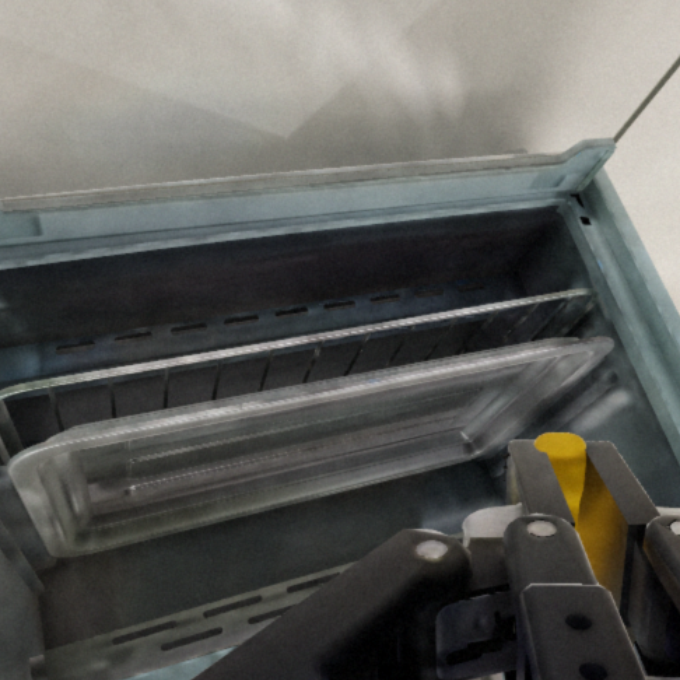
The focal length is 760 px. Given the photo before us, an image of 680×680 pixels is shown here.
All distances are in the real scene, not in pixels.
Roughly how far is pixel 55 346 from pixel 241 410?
101 millimetres

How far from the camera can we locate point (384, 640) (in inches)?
4.07

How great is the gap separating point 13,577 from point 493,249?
0.238m

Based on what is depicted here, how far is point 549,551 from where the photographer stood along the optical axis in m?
0.114

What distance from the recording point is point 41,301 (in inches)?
11.12

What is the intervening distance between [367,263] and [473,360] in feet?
0.253

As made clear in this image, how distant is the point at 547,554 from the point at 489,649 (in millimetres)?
16

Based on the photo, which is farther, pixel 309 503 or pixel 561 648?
pixel 309 503

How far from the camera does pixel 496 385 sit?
346mm

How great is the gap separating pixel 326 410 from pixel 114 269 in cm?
9.6

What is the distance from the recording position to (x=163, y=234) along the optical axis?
27.4cm

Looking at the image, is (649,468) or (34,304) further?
(649,468)

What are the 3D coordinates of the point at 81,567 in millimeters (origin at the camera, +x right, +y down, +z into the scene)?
(-121, 107, 367)

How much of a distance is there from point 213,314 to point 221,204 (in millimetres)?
75

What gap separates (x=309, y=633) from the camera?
0.323 ft

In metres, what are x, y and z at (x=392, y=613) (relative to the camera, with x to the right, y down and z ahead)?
(0.007, 0.038, 0.104)

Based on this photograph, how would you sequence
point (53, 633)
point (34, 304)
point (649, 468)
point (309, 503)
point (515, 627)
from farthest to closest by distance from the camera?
1. point (309, 503)
2. point (53, 633)
3. point (649, 468)
4. point (34, 304)
5. point (515, 627)

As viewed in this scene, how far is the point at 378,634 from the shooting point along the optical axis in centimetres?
10.2

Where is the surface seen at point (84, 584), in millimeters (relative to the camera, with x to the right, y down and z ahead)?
(-119, 114, 364)

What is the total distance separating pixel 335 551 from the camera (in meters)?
0.395

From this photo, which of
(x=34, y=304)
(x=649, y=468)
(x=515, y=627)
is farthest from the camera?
(x=649, y=468)

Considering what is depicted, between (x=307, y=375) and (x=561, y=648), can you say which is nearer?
(x=561, y=648)

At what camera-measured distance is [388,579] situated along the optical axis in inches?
4.31
